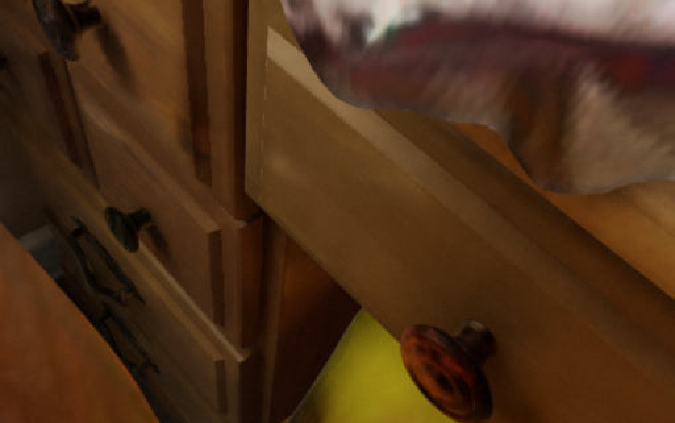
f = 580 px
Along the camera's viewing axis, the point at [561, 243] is 0.14 m out.
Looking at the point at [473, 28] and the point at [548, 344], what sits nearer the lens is the point at [473, 28].
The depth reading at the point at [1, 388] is 0.10 m.
